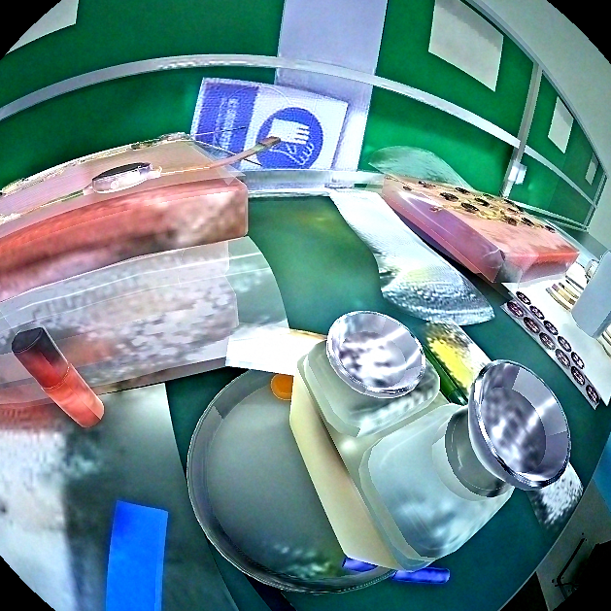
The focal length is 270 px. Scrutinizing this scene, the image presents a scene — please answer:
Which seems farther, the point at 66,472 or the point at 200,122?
the point at 200,122

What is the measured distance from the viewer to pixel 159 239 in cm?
12.9

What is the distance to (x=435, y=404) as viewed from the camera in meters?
0.103

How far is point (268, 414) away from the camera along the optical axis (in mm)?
176

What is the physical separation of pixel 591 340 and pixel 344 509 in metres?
0.518

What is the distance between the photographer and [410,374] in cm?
9.4

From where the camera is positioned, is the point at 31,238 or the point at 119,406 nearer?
the point at 31,238

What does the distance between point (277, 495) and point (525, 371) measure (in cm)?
14.5

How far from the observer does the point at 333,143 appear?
1.556 ft

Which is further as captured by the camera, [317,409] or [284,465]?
[284,465]

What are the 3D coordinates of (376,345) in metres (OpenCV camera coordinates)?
(0.029, 0.016, 0.108)

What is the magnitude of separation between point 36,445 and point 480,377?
0.900ft

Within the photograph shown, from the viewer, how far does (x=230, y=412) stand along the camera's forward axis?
0.173m

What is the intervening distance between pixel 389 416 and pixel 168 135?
1.228 ft

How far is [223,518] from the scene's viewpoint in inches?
4.63

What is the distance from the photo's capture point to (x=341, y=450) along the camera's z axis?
0.089 metres

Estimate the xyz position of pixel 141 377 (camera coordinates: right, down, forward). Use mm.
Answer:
(-121, 53, 169)
